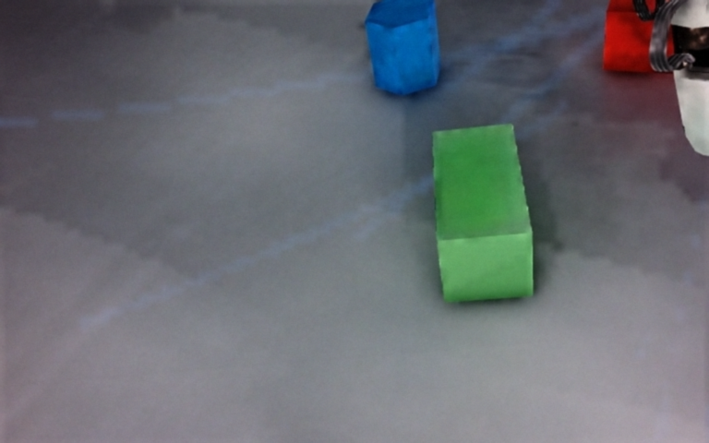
the surface at x=211, y=230 z-depth	30.5 centimeters
the small blue block @ x=391, y=41 observed depth	33.7 centimeters
depth excess of the surface at x=666, y=157 over the surface at x=459, y=437	7.6 centimeters
depth to the green rectangular block @ x=465, y=222	24.0 centimeters
camera depth of the surface at x=203, y=334	26.3 centimeters
the surface at x=118, y=54 depth value	43.7 centimeters
farther item, the surface at x=41, y=142 vs the surface at x=417, y=392	the surface at x=41, y=142
